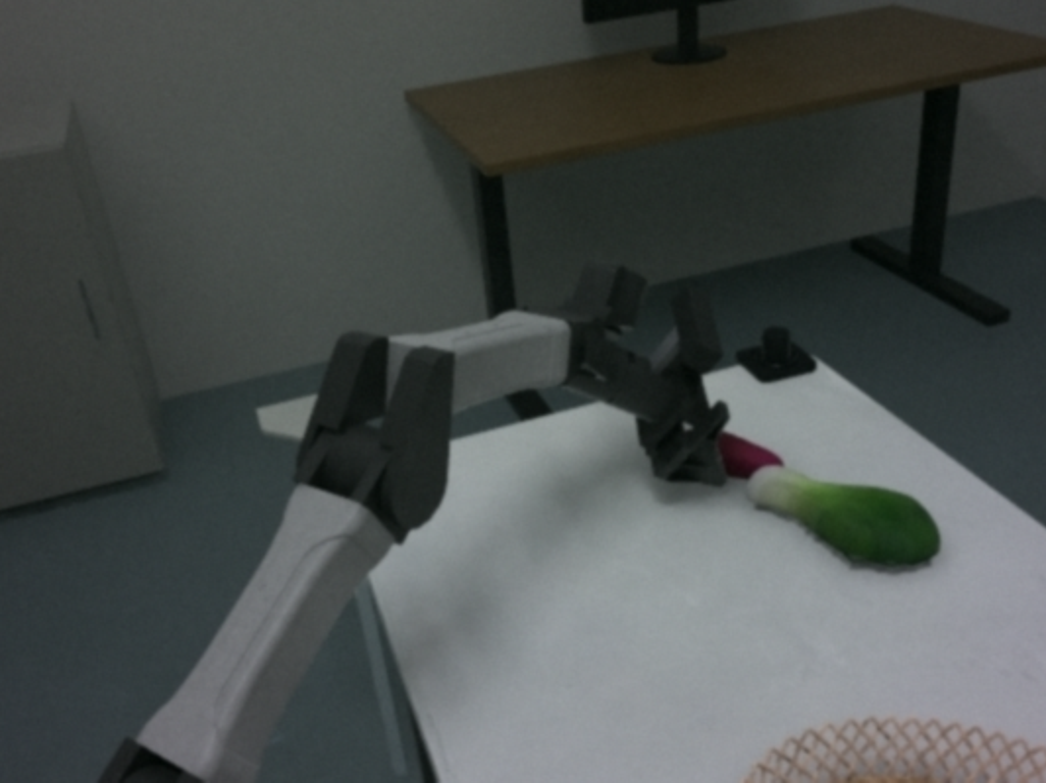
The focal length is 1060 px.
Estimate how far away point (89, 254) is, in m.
2.30
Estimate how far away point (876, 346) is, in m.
2.86
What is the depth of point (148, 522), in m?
2.47
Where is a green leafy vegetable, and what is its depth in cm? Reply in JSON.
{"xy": [846, 522], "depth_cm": 94.9}
